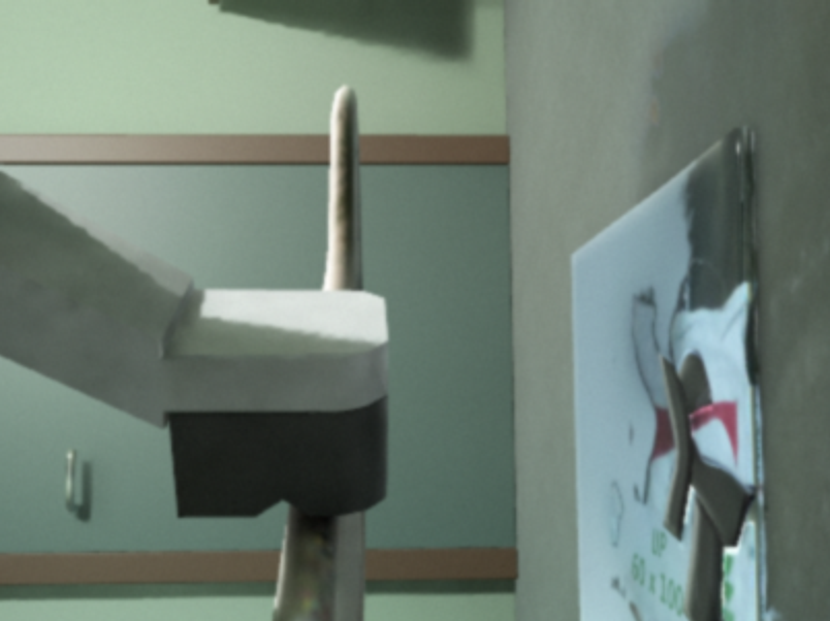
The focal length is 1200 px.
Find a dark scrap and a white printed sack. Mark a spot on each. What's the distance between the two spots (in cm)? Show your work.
Dark scrap: pixel (678, 518), depth: about 121.8 cm
White printed sack: pixel (692, 242), depth: about 116.6 cm
Offset in the image plane: about 27.8 cm
Depth offset = 121.8 - 116.6 = 5.2 cm
Straight-line distance = sqrt(offset in the image plane^2 + depth offset^2) = sqrt(27.8^2 + 5.2^2) = 28.3 cm
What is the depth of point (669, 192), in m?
1.25
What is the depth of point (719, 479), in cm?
107.6
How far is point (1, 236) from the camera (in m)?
0.10
